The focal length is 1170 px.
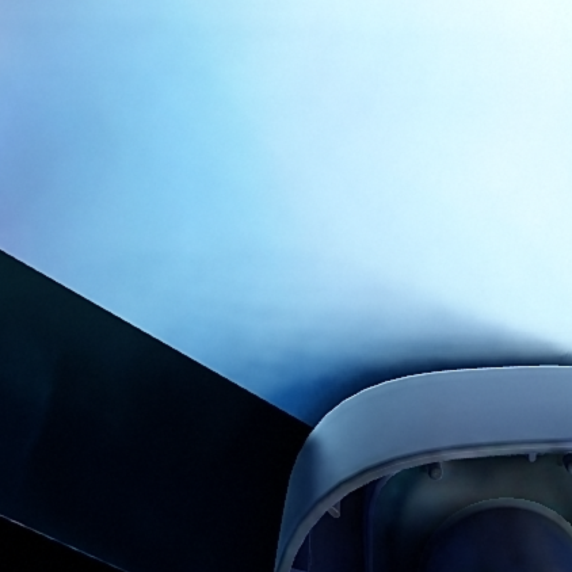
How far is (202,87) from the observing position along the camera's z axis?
20.0 cm

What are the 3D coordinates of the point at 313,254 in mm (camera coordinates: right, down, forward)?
(5, -6, 206)

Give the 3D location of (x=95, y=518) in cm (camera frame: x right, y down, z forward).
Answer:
(-3.6, 4.4, 22.0)

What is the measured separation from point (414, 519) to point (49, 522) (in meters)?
0.07

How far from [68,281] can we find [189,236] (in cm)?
2.3

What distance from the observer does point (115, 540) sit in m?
0.22

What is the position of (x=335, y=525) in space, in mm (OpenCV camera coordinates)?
(9, 44, 215)

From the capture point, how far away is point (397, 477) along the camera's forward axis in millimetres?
207

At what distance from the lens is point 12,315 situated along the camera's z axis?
0.693 feet

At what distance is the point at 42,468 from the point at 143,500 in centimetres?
1.9

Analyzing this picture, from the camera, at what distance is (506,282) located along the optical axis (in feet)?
0.68

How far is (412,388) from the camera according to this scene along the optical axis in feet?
0.64

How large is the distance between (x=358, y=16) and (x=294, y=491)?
7.9cm

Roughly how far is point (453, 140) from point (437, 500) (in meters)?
0.06

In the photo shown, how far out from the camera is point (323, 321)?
209 millimetres

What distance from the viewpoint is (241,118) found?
0.20 metres

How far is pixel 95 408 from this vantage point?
0.705ft
